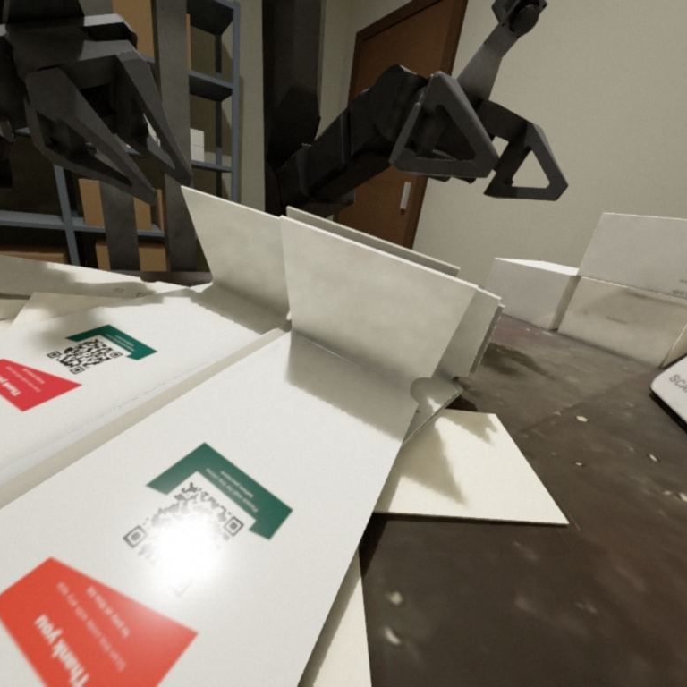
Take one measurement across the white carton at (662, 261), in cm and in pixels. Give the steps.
Real size ≈ 8.9 cm
Endpoints: (660, 293), (666, 217)
Size in pixels = √((666 − 660)² + (293 − 217)²) = 76 px
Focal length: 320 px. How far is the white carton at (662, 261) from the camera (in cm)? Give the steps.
Depth = focal length × real size / size in pixels = 320 × 8.9 / 76 = 37.5 cm
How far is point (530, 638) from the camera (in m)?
0.110
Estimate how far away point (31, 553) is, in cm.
9.0
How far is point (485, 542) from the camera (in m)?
0.141
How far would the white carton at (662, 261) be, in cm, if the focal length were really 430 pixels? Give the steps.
Depth = focal length × real size / size in pixels = 430 × 8.9 / 76 = 50.4 cm
